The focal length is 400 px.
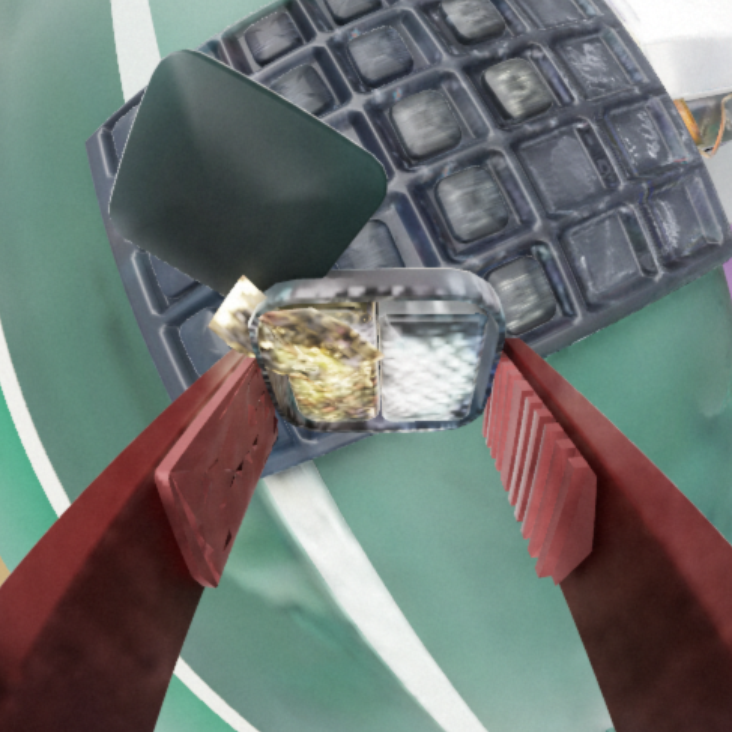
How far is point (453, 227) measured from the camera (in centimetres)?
21.5

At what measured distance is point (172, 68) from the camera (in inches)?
1.54

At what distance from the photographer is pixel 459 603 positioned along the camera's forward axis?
0.295 metres

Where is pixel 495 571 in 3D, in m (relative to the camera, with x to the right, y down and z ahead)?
(0.102, 0.170, 0.283)

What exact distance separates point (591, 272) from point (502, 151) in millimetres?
94

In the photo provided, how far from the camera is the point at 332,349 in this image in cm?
6.8

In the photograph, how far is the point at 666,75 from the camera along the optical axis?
0.201 meters

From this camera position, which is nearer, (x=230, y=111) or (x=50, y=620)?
(x=50, y=620)

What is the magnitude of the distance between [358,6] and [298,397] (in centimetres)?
27.4

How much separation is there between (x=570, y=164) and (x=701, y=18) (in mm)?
250

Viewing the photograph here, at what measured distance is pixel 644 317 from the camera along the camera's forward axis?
0.227 m

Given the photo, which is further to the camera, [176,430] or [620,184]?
[620,184]

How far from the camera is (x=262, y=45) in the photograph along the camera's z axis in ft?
0.679

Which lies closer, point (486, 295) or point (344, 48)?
point (486, 295)

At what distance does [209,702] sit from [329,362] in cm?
64.0

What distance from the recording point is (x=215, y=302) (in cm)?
25.9

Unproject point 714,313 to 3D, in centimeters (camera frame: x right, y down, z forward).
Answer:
(26.2, -3.6, 21.5)
